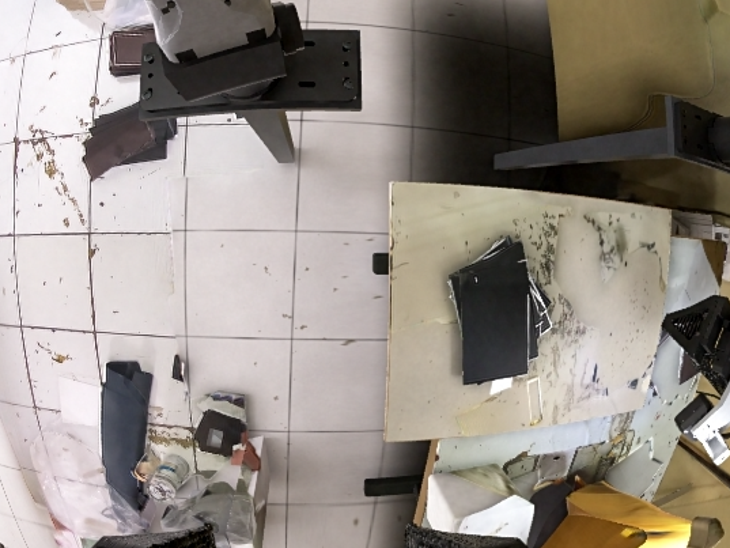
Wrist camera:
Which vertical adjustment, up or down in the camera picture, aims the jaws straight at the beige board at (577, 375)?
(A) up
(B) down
(A)

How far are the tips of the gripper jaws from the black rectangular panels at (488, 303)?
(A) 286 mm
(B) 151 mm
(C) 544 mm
(A)

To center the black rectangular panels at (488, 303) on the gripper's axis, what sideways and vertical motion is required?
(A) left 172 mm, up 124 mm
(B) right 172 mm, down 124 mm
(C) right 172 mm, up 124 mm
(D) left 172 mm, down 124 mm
(C)

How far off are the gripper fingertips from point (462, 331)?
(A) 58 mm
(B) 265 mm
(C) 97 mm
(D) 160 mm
(B)

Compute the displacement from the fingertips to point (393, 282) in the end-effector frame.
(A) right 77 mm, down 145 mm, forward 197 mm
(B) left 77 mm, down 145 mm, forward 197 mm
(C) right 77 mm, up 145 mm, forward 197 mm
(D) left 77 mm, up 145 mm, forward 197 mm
(C)

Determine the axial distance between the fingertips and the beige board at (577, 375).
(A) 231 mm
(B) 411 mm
(A)

